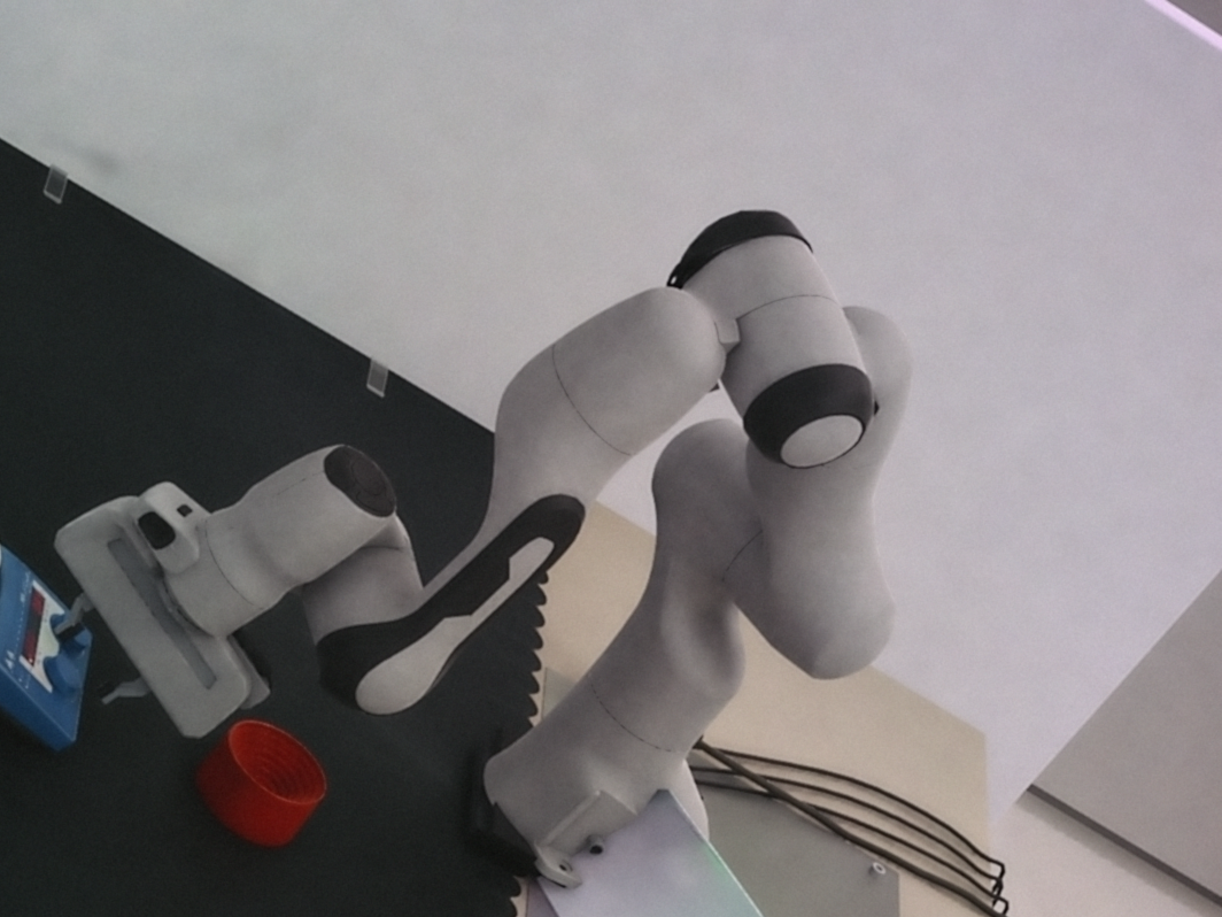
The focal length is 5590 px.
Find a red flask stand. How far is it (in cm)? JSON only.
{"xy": [254, 754], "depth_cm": 463.0}
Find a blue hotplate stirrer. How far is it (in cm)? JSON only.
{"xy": [0, 632], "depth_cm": 448.1}
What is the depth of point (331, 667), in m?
4.417
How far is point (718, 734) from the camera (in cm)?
517.3
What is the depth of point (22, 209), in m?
5.129
